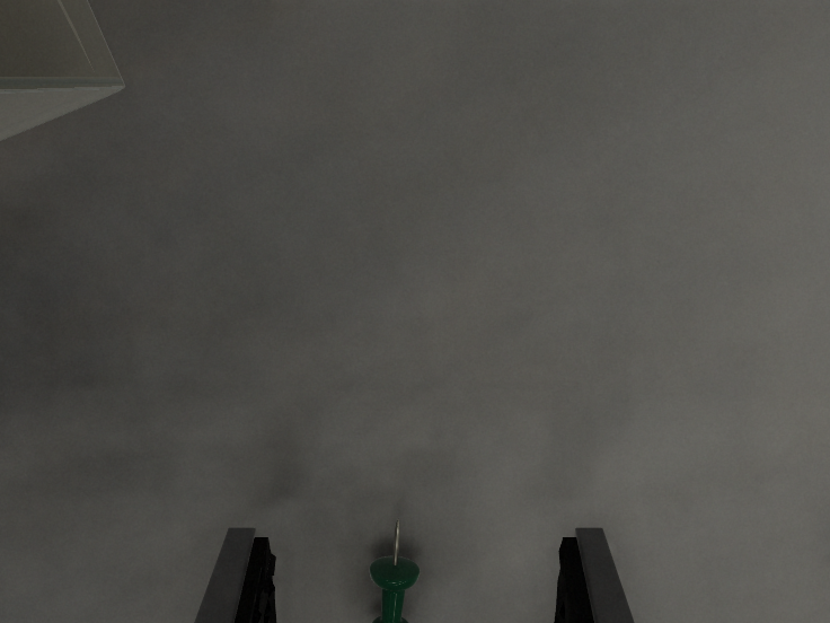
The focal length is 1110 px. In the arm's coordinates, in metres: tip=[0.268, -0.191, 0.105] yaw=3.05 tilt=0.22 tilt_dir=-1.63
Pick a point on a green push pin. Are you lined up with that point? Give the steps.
Green push pin: at (402, 579)
Where the gripper would land: (418, 515)
Offset right in the image ≈ -0.003 m
Offset up in the image ≈ -0.008 m
Image right, in the arm's axes = (cos(yaw), sin(yaw)) = (cos(3.05), sin(3.05)) = (-0.996, 0.091)
Image up, in the arm's axes = (-sin(yaw), cos(yaw)) = (-0.091, -0.996)
Move = offset right × image right + offset up × image up = -0.003 × (-0.996, 0.091) + (-0.008) × (-0.091, -0.996) = (0.004, 0.008) m
Target = tip + move = (0.268, -0.191) + (0.004, 0.008) = (0.272, -0.183) m
Distance to move = √(0.004² + 0.008²) = 0.009 m
Lined up (within 0.02 m)? 0.009 < 0.02, so yes
